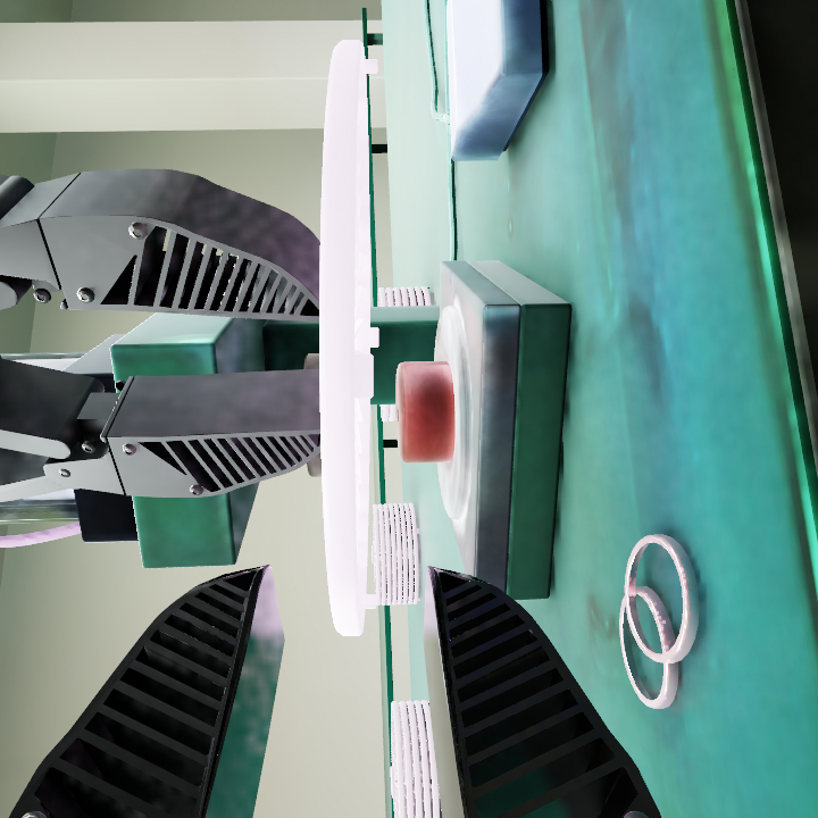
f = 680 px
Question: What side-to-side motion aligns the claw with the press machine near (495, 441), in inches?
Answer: It comes to 1.9 inches to the right.

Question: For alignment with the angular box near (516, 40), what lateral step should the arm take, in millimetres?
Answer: About 56 millimetres to the right.

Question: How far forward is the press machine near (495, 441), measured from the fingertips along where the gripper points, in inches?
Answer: 4.7 inches forward.

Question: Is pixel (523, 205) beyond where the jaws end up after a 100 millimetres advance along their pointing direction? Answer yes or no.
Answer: yes

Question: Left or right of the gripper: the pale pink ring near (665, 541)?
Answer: Pretty sure it's right.

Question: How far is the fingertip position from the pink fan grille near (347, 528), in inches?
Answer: It measures 0.5 inches.

